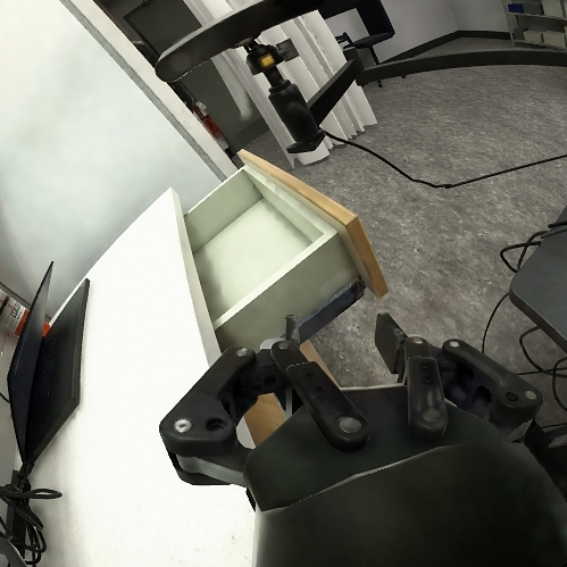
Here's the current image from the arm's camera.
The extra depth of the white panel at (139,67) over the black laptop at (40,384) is 0.076 m.
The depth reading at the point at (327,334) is 1.201 m.
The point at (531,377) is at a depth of 0.652 m.
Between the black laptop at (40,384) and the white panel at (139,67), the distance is 0.712 m.
